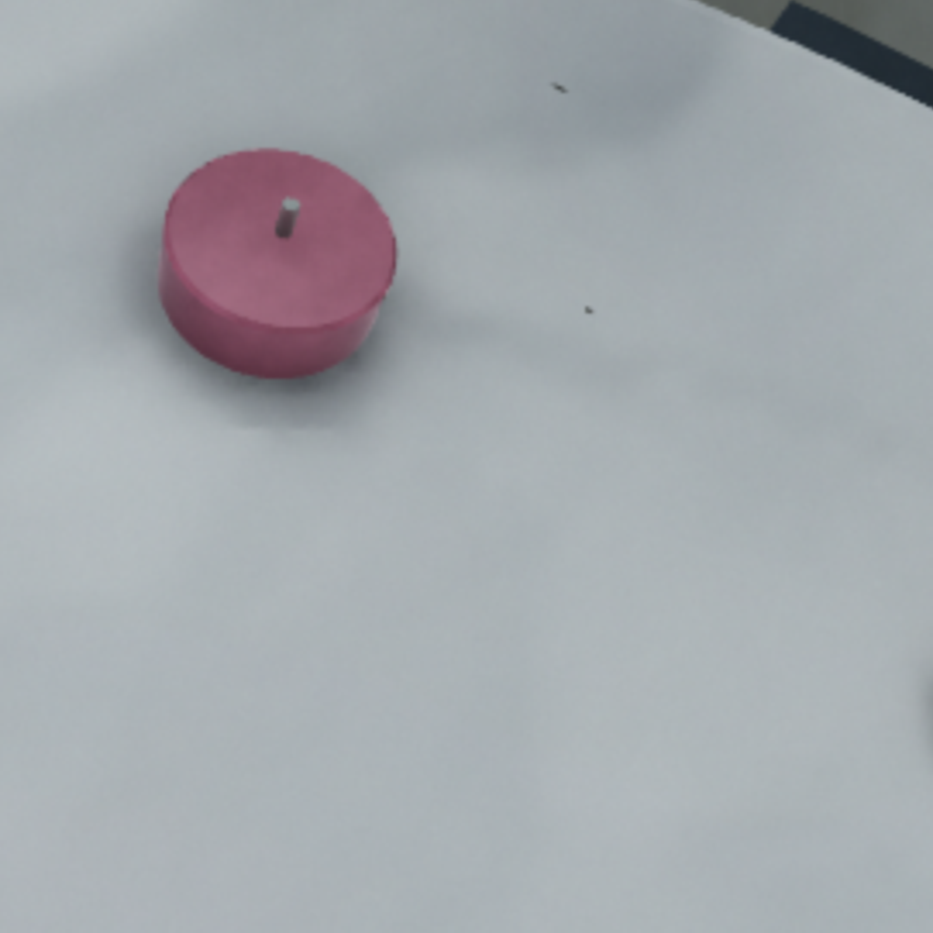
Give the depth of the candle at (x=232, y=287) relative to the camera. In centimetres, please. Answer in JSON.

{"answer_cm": 13.5}

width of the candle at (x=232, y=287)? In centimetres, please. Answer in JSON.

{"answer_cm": 3.5}

